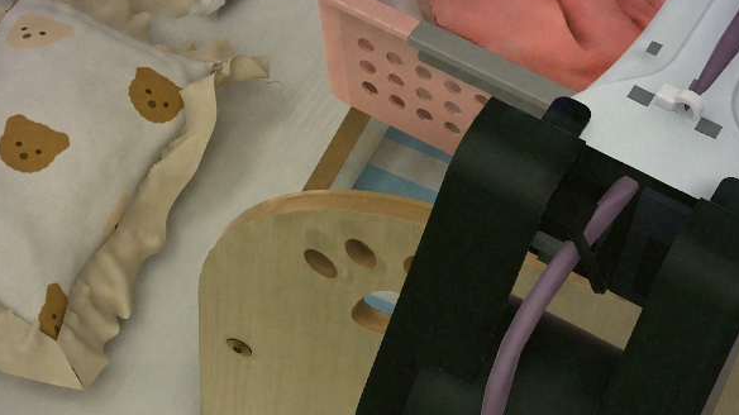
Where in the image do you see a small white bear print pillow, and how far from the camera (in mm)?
[34,125], 1046 mm

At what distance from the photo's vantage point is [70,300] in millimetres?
1031

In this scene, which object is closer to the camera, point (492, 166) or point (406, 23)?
point (492, 166)

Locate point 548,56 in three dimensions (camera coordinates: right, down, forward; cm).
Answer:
(8.0, -6.8, 88.5)

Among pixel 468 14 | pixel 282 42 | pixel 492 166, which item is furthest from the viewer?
pixel 282 42

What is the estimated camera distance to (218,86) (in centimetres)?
110.2

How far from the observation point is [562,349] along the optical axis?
1.876ft

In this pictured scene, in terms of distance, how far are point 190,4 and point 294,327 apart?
13.38 inches

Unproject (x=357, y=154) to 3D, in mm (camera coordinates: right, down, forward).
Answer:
(-6, -27, 1001)

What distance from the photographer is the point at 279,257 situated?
0.867 meters

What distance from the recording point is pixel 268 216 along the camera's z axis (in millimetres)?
845

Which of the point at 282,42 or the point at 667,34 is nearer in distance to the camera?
the point at 667,34

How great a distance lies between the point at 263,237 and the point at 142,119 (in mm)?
234

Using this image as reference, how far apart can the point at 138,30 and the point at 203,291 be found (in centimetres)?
26.5

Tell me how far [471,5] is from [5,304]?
0.291 metres

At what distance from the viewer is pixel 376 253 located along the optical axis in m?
0.831

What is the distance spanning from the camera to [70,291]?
1027mm

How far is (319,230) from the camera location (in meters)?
0.836
